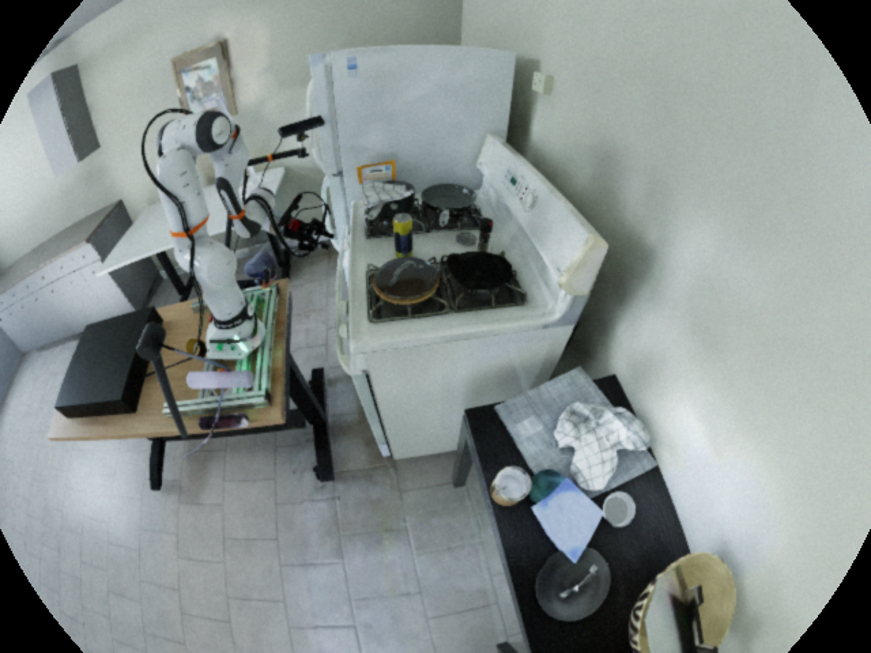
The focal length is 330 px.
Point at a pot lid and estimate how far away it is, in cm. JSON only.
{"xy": [411, 283], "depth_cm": 85.6}
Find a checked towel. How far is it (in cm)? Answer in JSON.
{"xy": [611, 426], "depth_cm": 74.7}
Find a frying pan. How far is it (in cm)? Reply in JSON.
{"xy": [462, 196], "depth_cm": 121.8}
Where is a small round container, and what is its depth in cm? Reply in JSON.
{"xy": [516, 487], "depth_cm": 72.4}
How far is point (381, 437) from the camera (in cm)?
125.8
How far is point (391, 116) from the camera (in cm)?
105.3
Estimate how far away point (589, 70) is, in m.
0.724
